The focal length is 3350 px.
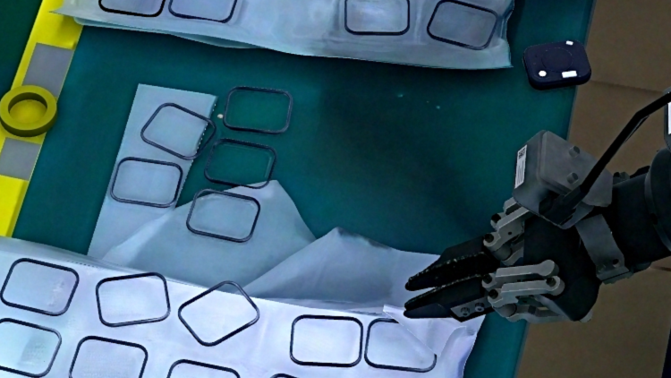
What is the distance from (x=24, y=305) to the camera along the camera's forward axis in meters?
2.029

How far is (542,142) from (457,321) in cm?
18.5

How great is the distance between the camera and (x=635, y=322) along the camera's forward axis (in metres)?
2.828

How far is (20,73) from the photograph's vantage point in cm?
221.3

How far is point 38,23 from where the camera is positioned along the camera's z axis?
2239 mm

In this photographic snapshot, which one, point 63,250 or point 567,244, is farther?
point 63,250

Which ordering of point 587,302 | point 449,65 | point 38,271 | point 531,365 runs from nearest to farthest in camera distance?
point 587,302, point 38,271, point 449,65, point 531,365

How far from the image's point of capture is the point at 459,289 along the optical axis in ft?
6.418

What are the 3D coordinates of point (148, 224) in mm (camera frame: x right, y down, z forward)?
(-119, 22, 2132)

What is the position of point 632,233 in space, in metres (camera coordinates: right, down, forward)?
(0.168, 0.025, 1.892)

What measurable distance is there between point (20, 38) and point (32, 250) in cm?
20.8

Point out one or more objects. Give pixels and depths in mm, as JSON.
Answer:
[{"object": "dark frame ring", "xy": [338, 365], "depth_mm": 2003}, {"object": "white paper strip", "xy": [145, 100], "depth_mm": 2195}]

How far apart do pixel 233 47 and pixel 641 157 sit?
1.847 ft

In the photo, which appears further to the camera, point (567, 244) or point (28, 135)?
point (28, 135)

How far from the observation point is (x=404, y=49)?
7.232 ft

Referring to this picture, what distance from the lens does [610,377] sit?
2.898m

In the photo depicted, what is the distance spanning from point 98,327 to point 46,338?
3.2cm

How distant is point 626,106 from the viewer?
2.616 metres
